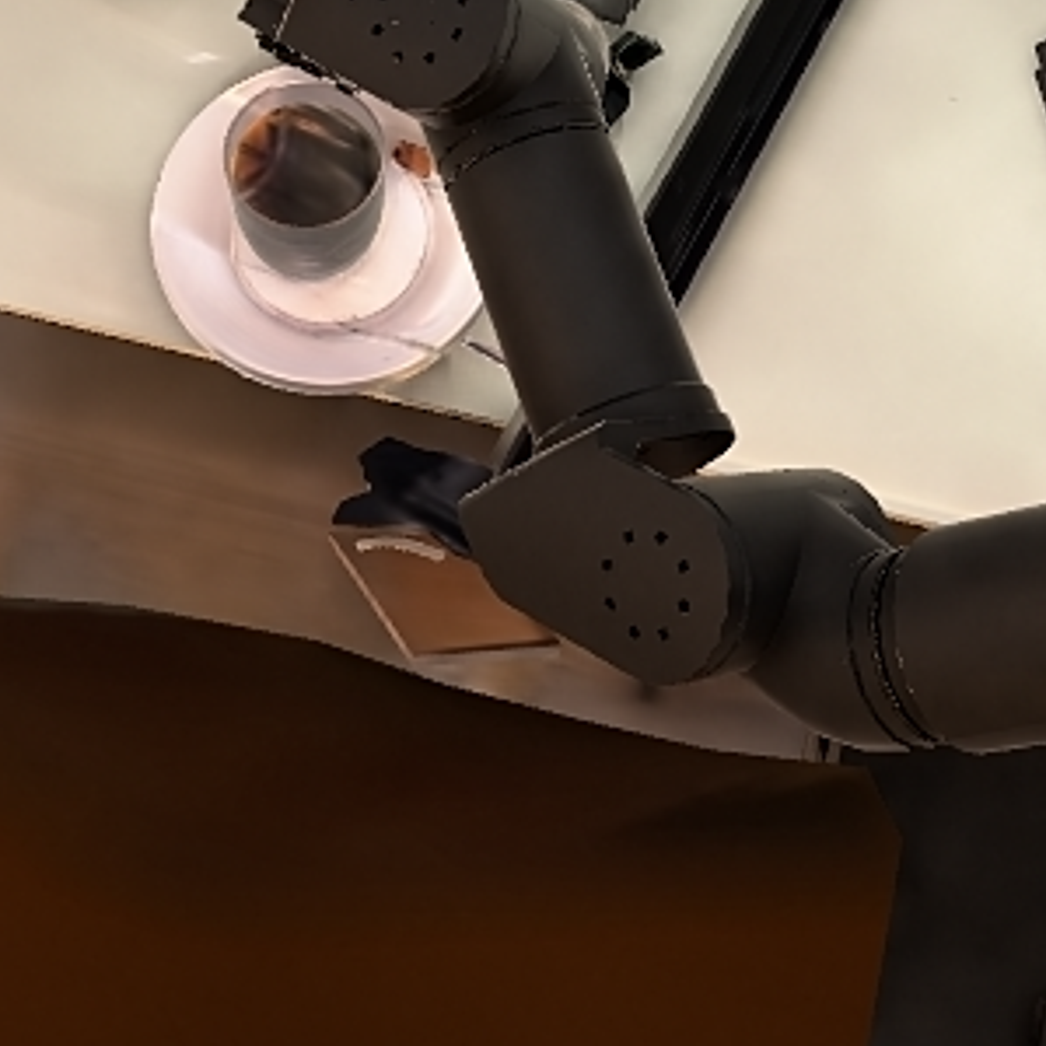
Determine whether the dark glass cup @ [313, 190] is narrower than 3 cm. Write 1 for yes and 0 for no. 0
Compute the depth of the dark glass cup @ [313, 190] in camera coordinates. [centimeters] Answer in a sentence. It's about 131 cm away.
